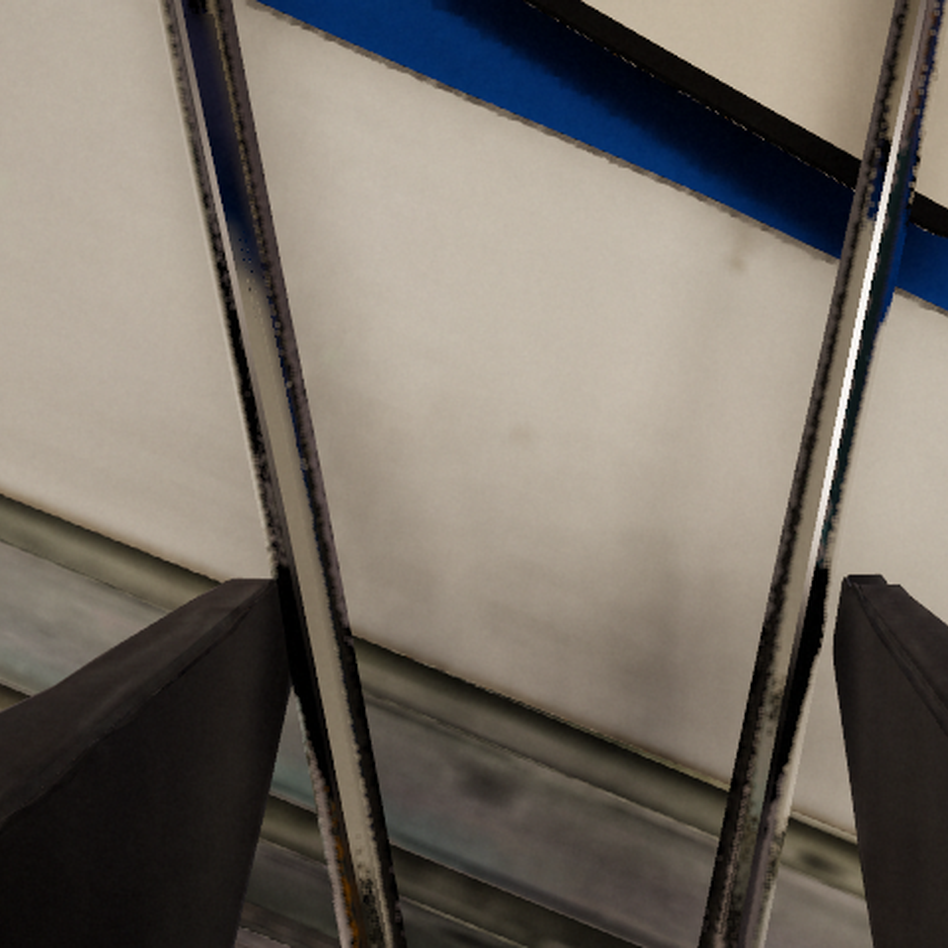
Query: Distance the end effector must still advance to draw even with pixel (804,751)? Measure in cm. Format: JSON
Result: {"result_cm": 2.4}
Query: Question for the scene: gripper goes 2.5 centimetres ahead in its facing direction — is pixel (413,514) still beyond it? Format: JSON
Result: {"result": true}
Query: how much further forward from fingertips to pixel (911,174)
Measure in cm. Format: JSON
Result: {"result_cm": 3.3}
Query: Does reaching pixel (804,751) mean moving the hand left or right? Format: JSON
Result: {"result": "right"}
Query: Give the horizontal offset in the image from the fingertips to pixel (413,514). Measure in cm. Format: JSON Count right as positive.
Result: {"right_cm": -2.2}
